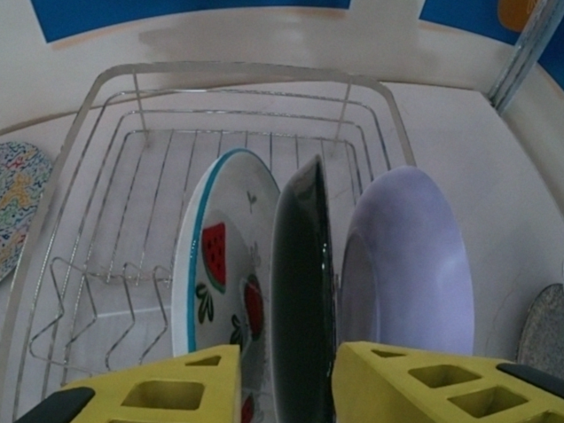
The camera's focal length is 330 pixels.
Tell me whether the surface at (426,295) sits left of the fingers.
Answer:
no
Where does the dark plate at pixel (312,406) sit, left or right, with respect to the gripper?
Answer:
right
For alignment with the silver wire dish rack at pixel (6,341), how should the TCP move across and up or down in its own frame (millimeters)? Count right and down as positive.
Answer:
[-175, 79]
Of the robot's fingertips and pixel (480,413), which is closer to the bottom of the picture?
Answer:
pixel (480,413)
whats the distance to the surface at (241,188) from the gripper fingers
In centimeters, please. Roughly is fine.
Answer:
15
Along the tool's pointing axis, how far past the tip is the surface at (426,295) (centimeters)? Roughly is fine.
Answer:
4
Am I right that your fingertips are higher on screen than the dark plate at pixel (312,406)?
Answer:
yes
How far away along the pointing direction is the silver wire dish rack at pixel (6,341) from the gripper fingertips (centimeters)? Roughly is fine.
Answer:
9
